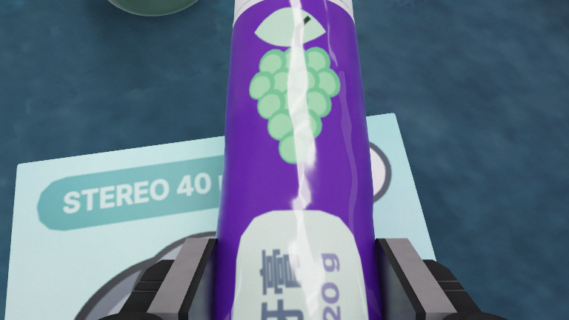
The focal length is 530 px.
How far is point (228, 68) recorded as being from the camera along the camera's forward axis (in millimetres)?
356

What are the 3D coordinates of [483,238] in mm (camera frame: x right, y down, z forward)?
(114, 45, 305)

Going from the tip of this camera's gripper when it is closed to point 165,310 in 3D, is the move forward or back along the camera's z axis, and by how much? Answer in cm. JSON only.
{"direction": "back", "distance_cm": 3.2}

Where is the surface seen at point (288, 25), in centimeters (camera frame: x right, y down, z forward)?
(0.1, -3.2, 12.8)

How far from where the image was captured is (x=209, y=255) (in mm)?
107

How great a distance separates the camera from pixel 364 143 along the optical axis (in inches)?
4.90

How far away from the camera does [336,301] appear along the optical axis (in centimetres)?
10.8

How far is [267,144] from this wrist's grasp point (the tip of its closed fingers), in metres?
0.03

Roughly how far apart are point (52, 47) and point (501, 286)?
1.051ft

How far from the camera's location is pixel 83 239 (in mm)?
198

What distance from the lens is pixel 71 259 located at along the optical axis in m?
0.20

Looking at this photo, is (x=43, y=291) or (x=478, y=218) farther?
(x=478, y=218)

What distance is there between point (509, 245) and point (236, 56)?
23.2 centimetres

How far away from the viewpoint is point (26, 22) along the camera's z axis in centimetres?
37.1

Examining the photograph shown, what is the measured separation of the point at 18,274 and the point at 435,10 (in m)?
0.31

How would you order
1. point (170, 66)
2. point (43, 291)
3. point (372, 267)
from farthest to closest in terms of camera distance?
point (170, 66) → point (43, 291) → point (372, 267)

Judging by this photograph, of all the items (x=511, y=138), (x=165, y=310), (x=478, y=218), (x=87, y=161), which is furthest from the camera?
(x=511, y=138)

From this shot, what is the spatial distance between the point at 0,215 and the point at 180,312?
0.27 metres

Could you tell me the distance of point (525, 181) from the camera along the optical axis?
321 mm

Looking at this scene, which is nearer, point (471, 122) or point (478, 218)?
point (478, 218)

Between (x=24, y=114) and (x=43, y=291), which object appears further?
(x=24, y=114)

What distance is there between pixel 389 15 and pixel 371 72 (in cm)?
5.2

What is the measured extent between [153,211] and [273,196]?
10.3 centimetres

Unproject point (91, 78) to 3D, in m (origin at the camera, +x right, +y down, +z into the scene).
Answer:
(-0.127, -0.054, 0.351)

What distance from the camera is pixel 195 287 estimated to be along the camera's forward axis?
93mm

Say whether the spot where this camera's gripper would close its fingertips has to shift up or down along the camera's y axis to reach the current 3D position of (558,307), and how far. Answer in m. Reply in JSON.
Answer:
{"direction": "down", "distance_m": 0.052}

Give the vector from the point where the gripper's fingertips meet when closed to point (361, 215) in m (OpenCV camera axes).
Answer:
(0.014, -0.016, 0.001)
